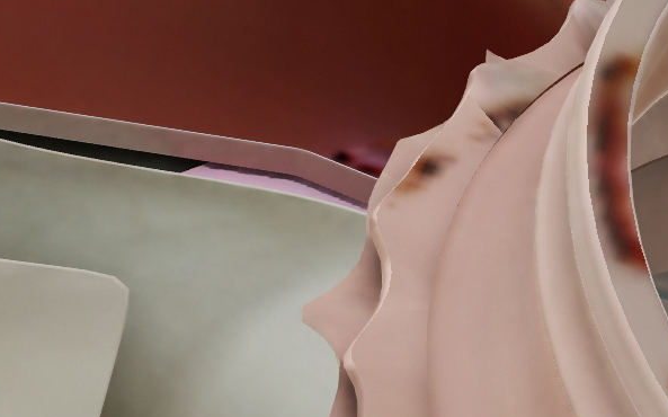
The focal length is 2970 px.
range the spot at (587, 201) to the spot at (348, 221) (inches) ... 5.1
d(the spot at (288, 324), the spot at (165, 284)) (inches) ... 0.6
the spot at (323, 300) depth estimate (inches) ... 7.9
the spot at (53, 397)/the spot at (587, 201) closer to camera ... spot at (587, 201)
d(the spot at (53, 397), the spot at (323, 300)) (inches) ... 3.4
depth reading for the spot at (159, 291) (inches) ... 12.4
